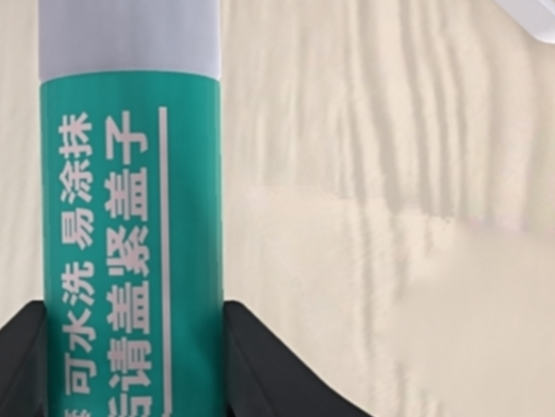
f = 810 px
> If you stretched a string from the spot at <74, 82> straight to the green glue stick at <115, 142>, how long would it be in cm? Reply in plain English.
About 0.9cm, straight-line.
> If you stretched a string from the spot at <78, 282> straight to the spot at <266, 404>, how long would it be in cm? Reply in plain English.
About 3.3cm, straight-line.
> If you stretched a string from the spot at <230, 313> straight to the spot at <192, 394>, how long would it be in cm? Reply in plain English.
About 1.2cm, straight-line.
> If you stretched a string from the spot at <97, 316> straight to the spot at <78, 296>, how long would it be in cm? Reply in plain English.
About 0.4cm, straight-line.
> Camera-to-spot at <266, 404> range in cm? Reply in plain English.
Its depth is about 8.0cm.
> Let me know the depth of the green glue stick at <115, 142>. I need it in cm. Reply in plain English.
Maybe 10.0cm.
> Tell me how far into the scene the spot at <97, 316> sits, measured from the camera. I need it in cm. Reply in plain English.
9.9cm, roughly.
